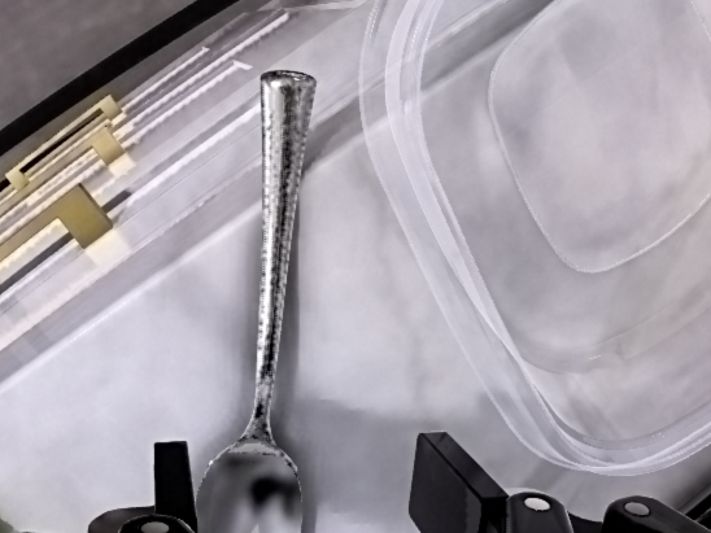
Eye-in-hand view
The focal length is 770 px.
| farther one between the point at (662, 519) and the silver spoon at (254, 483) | the silver spoon at (254, 483) |
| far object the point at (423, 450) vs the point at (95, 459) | the point at (95, 459) |
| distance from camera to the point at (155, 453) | 14.7 cm |
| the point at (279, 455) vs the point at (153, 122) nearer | the point at (279, 455) |
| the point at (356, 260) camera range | 21.9 cm |
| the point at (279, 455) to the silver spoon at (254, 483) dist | 1.6 cm |
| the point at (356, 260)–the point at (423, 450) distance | 7.0 cm |
